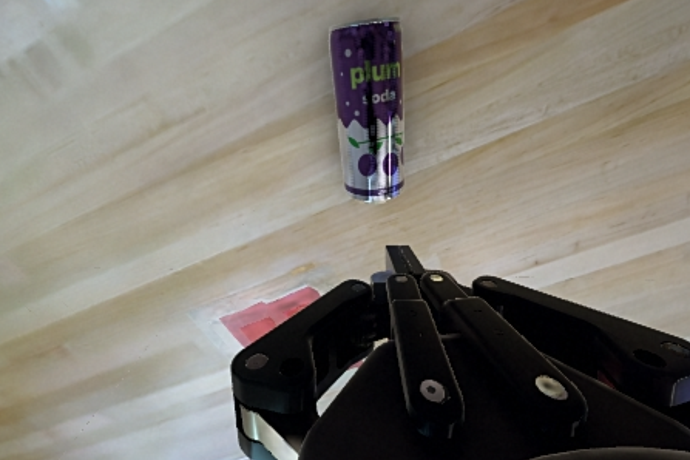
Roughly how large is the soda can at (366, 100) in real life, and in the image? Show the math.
True size ≈ 13.0 cm
Endpoints: (365, 20), (369, 203)
Size in pixels = √((369 − 365)² + (203 − 20)²) = 183 px
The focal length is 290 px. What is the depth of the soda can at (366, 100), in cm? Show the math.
Distance = focal length × true size ÷ size in pixels = 290 × 13.0 ÷ 183 = 20.6 cm
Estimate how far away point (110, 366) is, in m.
0.402
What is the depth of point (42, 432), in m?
0.469
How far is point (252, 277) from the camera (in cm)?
33.7
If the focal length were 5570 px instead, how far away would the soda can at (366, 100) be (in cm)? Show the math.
Distance = focal length × true size ÷ size in pixels = 5570 × 13.0 ÷ 183 = 395.7 cm
